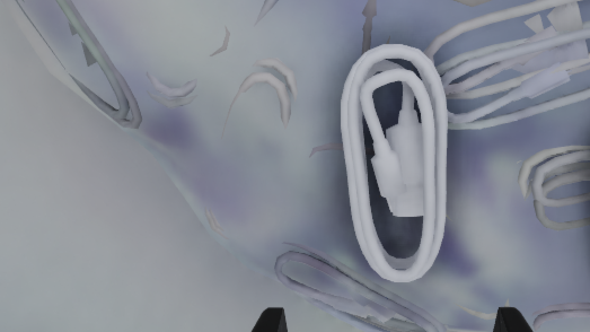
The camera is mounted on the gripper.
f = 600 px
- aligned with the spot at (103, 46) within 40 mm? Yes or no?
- No.
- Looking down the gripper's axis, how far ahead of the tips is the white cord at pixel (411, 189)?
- Approximately 62 mm.
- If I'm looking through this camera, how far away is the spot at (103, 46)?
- Approximately 179 mm.
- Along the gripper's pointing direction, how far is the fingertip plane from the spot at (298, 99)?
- Approximately 82 mm.
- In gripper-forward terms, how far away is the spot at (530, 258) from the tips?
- Approximately 62 mm.
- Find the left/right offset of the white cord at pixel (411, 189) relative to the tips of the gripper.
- Right 8 mm.
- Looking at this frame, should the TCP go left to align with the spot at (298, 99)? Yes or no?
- Yes.
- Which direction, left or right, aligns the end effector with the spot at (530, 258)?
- Right.
